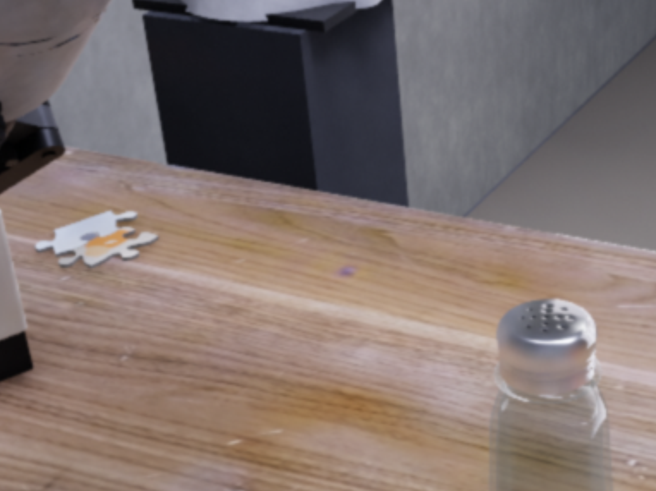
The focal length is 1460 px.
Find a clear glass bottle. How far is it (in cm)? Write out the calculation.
Location: (531, 450)
Opposite edges: (489, 473), (611, 473)
Apparent size = 611 - 489 = 122 px
True size ≈ 4.4 cm
Depth = focal length * true size / apparent size = 1460 * 4.4 / 122 = 52.7 cm
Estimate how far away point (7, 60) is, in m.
0.38
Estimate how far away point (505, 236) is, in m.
0.77
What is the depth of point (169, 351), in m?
0.69
